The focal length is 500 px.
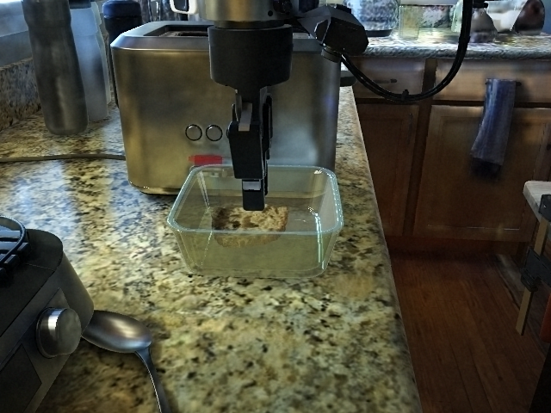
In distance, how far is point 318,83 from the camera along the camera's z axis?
547mm

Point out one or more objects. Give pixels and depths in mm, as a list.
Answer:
- steel spoon [108, 334]: 401 mm
- grey water bottle [47, 59]: 796 mm

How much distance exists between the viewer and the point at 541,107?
1.88m

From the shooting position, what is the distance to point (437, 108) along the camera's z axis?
1.90 m

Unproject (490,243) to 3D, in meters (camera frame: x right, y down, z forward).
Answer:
(0.962, 0.168, 2.242)

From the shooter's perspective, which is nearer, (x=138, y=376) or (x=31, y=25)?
(x=138, y=376)

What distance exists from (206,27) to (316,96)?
0.711 feet

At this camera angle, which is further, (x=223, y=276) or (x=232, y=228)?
(x=232, y=228)

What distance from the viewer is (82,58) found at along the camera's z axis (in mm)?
876

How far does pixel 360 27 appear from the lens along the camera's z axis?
0.39 metres

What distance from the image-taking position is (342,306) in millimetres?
440

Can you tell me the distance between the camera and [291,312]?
432mm

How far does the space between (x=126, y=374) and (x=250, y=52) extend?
27.3 centimetres

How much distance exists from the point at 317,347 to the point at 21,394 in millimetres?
208

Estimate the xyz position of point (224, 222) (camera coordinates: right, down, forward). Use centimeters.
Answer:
(-5.6, 1.7, 54.3)

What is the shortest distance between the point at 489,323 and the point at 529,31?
1196mm

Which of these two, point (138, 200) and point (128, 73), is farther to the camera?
point (138, 200)

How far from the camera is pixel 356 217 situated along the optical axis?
0.59 metres
